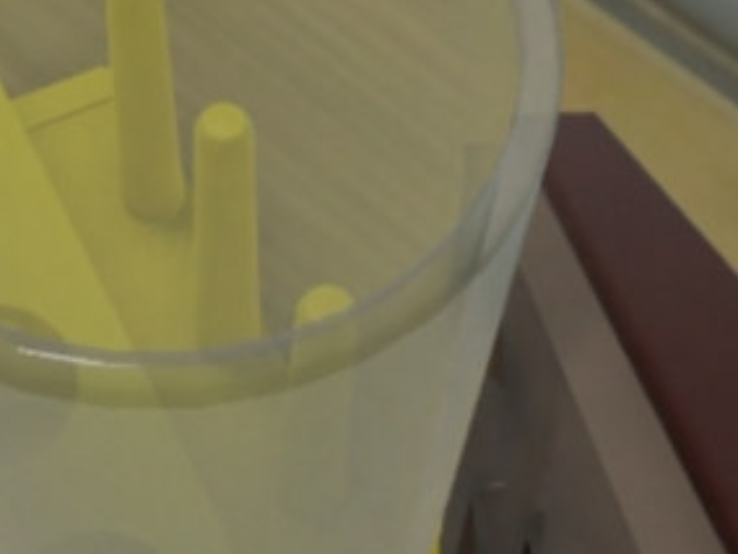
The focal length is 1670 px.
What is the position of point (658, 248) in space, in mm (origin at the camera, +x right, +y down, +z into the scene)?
(9, -1, 53)

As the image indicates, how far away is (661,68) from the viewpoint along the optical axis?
0.325 m

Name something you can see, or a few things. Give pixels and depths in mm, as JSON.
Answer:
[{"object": "clear test tube", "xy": [170, 175], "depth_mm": 63}]

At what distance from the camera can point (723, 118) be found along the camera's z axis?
0.321 m

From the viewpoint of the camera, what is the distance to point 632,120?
319 millimetres

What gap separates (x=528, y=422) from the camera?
49 millimetres

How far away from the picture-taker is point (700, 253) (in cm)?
5.3

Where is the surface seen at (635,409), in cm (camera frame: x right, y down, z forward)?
(0.7, 0.4, 4.4)

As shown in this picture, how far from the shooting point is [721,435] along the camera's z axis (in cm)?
4.2

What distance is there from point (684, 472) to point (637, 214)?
0.016m

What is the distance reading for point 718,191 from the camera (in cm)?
31.3

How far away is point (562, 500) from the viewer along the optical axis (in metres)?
0.045
